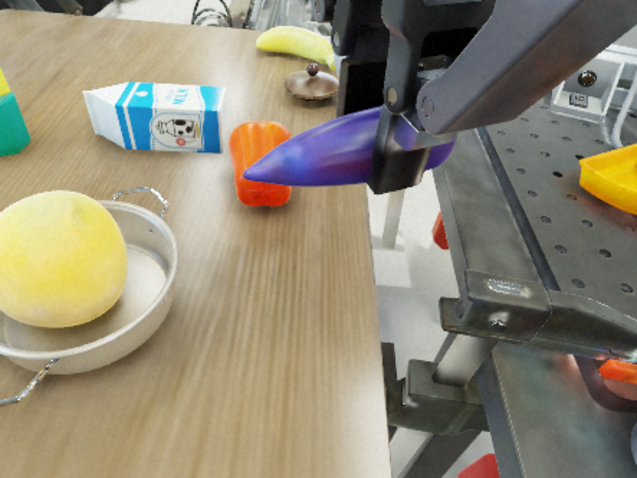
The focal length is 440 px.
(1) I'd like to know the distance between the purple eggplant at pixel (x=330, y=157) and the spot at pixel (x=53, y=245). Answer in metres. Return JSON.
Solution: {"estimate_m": 0.125}
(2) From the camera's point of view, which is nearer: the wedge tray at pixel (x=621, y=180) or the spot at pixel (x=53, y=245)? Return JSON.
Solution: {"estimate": "spot at pixel (x=53, y=245)"}
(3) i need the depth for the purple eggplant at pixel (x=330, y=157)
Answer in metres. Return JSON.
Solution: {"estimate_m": 0.159}
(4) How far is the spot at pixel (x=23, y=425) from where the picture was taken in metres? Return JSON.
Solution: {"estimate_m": 0.193}
